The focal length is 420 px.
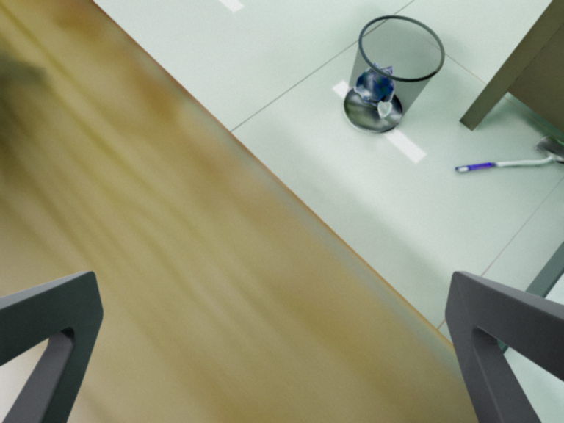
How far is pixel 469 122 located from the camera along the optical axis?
4.392 ft

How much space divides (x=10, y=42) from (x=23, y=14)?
4.0 centimetres

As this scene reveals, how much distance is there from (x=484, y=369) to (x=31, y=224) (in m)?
0.354

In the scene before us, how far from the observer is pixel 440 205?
48.48 inches

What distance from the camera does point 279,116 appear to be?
1.313 m

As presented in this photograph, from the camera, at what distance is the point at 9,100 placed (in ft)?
1.278

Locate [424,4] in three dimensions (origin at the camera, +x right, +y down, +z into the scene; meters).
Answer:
(0.535, -0.781, 1.588)

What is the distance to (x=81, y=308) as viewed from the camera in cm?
9.8

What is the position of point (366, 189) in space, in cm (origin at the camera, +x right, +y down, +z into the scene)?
(24.6, -6.5, 123.2)

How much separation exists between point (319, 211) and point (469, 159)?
516 mm

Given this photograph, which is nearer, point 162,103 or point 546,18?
point 162,103

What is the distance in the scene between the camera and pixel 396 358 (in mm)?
325

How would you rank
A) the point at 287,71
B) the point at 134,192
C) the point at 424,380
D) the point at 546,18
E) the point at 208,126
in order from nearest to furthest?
the point at 424,380, the point at 134,192, the point at 208,126, the point at 546,18, the point at 287,71

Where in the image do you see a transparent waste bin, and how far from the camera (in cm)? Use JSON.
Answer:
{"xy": [414, 46], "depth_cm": 121.8}

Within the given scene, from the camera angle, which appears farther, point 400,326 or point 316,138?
point 316,138

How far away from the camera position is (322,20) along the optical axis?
4.930ft

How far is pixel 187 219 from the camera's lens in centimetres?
35.7

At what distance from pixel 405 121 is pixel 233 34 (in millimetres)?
646
